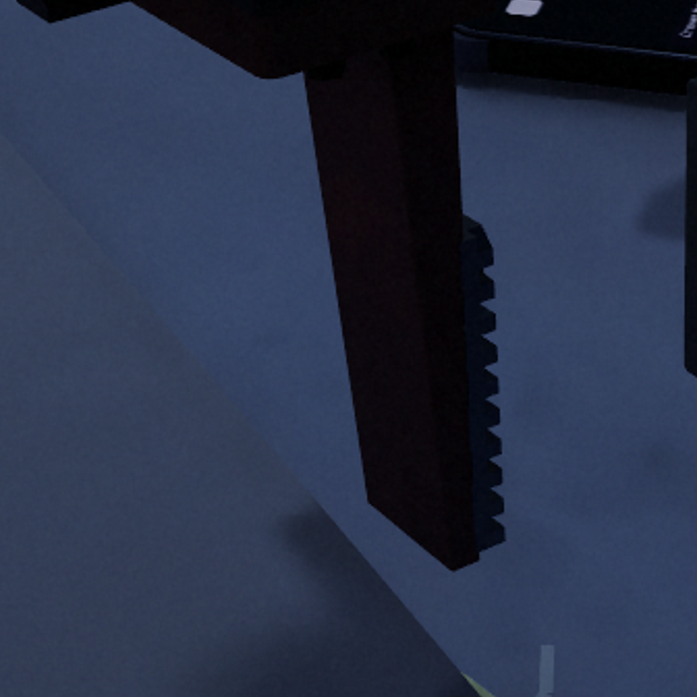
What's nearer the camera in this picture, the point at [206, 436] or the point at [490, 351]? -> the point at [490, 351]
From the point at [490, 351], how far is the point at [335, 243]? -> 0.8 inches
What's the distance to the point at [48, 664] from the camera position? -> 10.7 inches
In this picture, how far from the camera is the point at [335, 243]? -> 9.6 inches
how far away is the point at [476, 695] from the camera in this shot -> 10.2 inches
